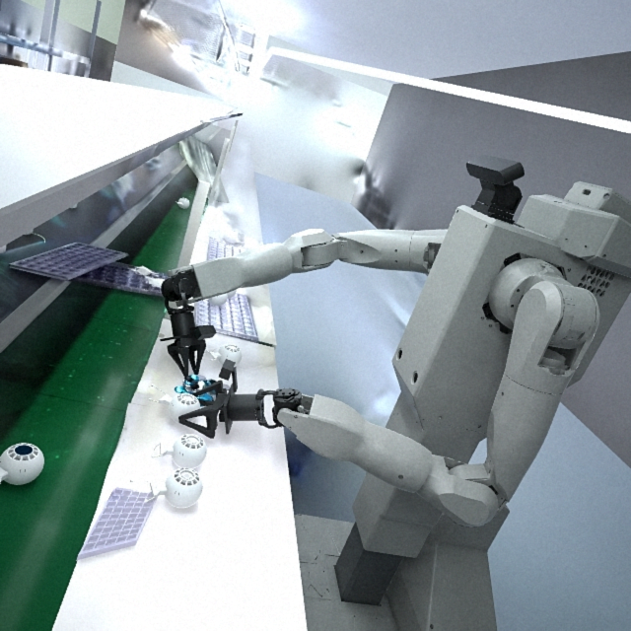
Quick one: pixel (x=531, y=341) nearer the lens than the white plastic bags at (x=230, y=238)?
Yes.

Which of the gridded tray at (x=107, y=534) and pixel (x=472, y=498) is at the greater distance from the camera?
pixel (x=472, y=498)

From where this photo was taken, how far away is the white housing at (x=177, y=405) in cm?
107

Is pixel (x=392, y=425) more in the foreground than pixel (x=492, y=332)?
No.

